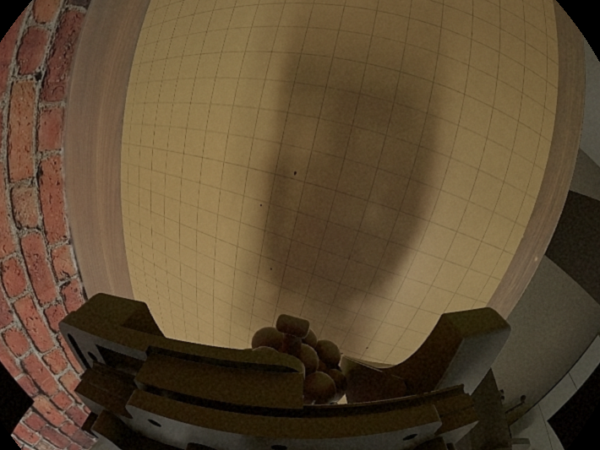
(1) From this vantage point, how far off is the spot at x=351, y=288, in inches?
Solution: 7.9 inches
(2) what depth is the spot at x=183, y=333 at
Give it in inches.
Solution: 12.0 inches
(3) What's the camera depth reading for the spot at x=74, y=114, in inches?
Solution: 10.5 inches
(4) What is the depth value of the spot at x=359, y=257, in inches?
Solution: 7.5 inches
(5) Hey, which is nearer the camera, the spot at x=121, y=62 or the spot at x=363, y=37?
Solution: the spot at x=363, y=37
